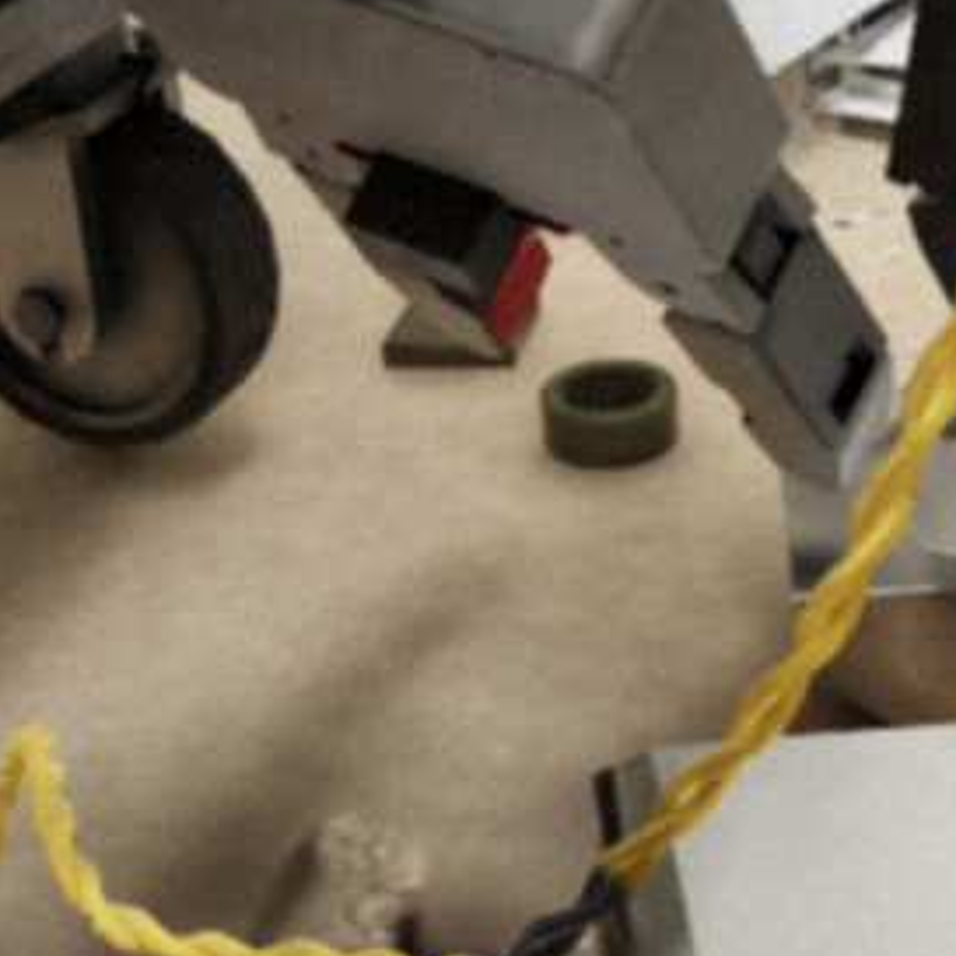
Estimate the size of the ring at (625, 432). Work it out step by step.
True span ≈ 5.3 cm
Opposite edges: (539, 413), (678, 413)
Span in the image = 678 − 539 = 139 px
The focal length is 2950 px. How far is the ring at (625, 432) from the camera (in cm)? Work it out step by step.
Distance = focal length × true span ÷ span in the image = 2950 × 5.3 ÷ 139 = 112.5 cm
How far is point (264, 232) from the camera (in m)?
1.11
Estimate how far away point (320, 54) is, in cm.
74.9
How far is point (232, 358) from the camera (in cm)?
110.3
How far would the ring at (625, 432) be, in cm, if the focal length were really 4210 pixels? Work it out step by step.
Distance = focal length × true span ÷ span in the image = 4210 × 5.3 ÷ 139 = 160.5 cm
